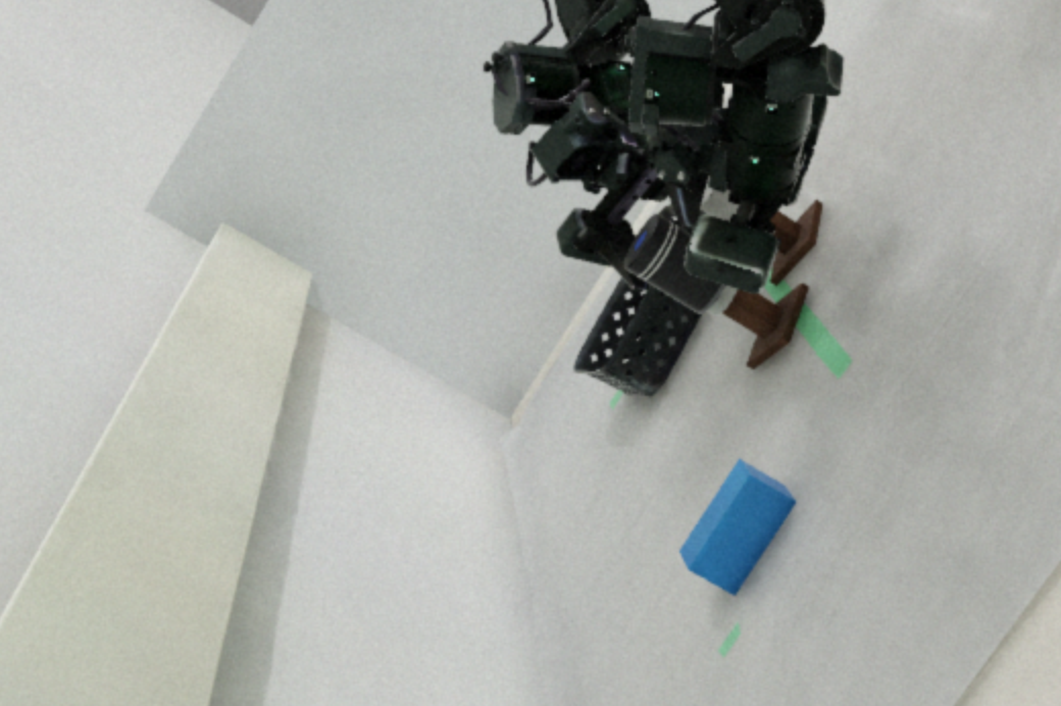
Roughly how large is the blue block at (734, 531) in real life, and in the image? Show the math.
True size ≈ 8.4 cm
Endpoints: (704, 578), (769, 477)
Size in the image = √((769 - 704)² + (578 - 477)²) = 120 px
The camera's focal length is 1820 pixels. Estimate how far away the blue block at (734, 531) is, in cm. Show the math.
Distance from the camera = focal length · true size / size in the image = 1820 · 8.4 / 120 = 127.4 cm
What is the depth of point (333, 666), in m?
1.302
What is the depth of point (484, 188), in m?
2.242
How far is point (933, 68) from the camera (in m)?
1.527
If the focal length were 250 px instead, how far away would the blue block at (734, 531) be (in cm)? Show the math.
Distance from the camera = focal length · true size / size in the image = 250 · 8.4 / 120 = 17.5 cm
